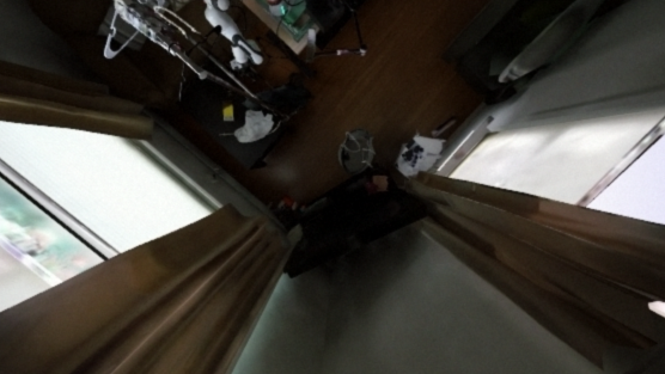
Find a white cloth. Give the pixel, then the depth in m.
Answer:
[254, 128], 2.079 m

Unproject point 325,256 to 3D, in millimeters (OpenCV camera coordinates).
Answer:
(-41, 426, 1472)

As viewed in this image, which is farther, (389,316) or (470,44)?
(470,44)

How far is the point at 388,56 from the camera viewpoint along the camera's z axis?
2406 mm

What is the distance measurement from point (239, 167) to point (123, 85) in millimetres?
1180

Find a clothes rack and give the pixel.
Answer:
[203,74]

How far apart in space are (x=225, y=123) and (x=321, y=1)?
127.0cm

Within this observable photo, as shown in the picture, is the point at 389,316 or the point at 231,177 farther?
the point at 231,177

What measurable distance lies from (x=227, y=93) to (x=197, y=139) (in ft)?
2.767

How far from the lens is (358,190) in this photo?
2.086 metres

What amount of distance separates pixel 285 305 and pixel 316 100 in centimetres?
195.5

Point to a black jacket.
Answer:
(284,98)

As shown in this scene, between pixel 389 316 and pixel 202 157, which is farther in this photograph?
pixel 202 157

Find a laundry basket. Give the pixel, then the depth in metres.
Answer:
(355, 163), 2.586 metres

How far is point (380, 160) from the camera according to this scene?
257.3cm

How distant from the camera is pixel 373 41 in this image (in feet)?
7.841

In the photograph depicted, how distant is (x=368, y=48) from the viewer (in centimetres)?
240.3

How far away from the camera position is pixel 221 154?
104.72 inches

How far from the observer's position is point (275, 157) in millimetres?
2631

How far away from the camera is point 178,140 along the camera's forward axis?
2509 mm

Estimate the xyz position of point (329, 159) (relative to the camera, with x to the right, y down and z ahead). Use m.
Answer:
(-0.033, -0.310, 2.602)
